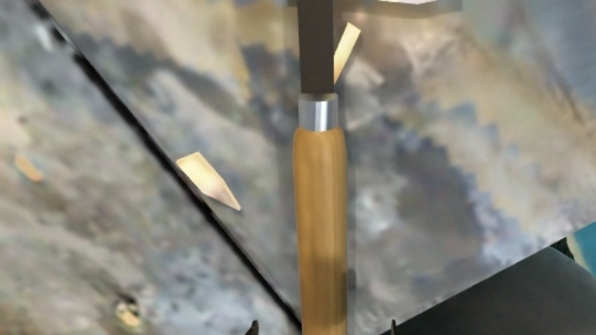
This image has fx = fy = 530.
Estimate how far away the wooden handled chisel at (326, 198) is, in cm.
12.5
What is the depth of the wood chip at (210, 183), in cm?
12.5
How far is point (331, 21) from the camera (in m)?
0.107
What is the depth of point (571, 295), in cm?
30.7
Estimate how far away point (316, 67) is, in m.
0.111
